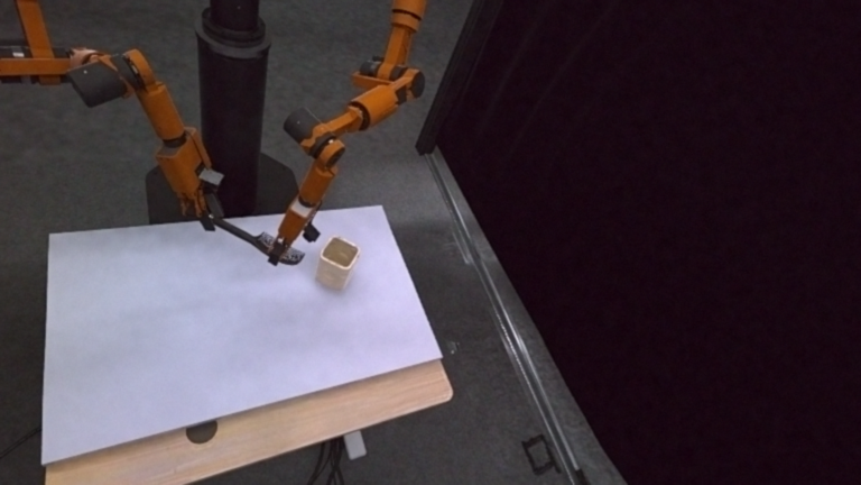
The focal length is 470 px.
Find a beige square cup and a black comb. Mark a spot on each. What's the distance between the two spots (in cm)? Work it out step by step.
Beige square cup: at (341, 254), depth: about 120.2 cm
Black comb: at (216, 220), depth: about 99.9 cm
Offset in the image plane: about 24.0 cm
Depth offset = 120.2 - 99.9 = 20.3 cm
Distance = sqrt(offset in the image plane^2 + depth offset^2) = sqrt(24.0^2 + 20.3^2) = 31.4 cm
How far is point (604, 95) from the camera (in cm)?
159.2
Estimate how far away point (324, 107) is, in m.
2.606
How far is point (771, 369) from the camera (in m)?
1.247
